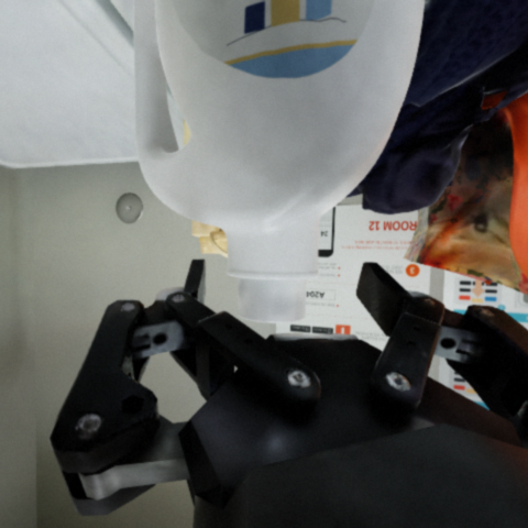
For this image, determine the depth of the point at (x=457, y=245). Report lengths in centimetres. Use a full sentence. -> The z-distance from the camera to the point at (x=457, y=245) is 40.5 centimeters.
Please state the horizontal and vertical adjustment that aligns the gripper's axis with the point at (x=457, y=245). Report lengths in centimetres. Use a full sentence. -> The alignment correction needed for the point at (x=457, y=245) in the tool frame is 28.8 centimeters right and 7.6 centimeters down.
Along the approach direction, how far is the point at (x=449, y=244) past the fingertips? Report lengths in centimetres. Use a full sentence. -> Looking down the gripper's axis, the fingertips are behind the point at (x=449, y=244) by 22.7 centimeters.
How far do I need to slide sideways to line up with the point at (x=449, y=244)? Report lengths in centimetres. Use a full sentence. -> Seen from the wrist camera, the point at (x=449, y=244) is offset from the fingertips by 28.5 centimeters right.
